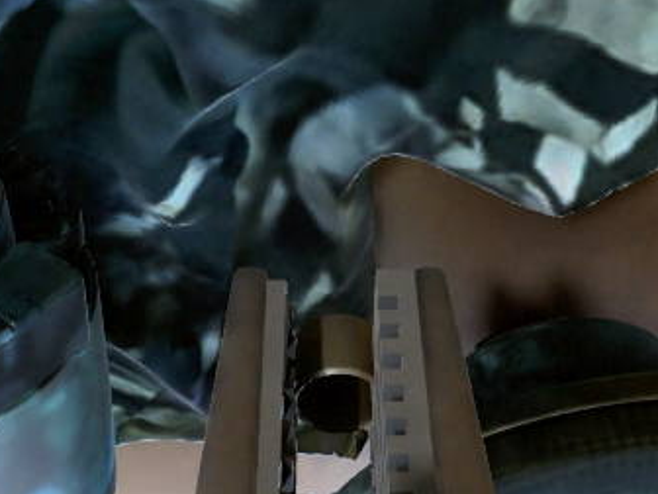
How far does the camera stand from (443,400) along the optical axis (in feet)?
0.325

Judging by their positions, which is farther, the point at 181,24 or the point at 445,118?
the point at 445,118

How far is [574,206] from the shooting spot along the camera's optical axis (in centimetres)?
25.0

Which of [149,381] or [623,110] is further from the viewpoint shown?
[149,381]

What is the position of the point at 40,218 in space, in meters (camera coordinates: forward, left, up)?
(0.214, 0.058, 0.006)

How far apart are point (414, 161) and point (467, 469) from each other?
0.168m

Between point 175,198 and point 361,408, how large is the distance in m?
0.119

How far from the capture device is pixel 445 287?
0.364ft

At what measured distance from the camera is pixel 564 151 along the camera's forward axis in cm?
24.5

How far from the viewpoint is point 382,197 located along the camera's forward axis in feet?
0.867

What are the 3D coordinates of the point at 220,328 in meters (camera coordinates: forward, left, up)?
(0.276, 0.028, -0.021)

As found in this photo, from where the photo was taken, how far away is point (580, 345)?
27.7 cm

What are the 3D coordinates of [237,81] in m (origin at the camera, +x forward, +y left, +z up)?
(0.206, 0.018, 0.032)

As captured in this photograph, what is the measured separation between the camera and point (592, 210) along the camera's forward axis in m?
0.274

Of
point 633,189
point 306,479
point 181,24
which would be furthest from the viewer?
point 306,479

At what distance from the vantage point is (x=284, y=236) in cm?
25.3

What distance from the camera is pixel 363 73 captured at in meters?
0.219

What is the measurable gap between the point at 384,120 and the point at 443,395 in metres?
0.131

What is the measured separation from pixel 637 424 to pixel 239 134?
0.101 metres

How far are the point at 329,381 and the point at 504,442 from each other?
0.104 meters

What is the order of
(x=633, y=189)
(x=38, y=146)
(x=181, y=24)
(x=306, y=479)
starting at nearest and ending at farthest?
(x=181, y=24)
(x=38, y=146)
(x=633, y=189)
(x=306, y=479)

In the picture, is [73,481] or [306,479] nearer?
[73,481]

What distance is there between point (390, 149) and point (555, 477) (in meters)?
0.078
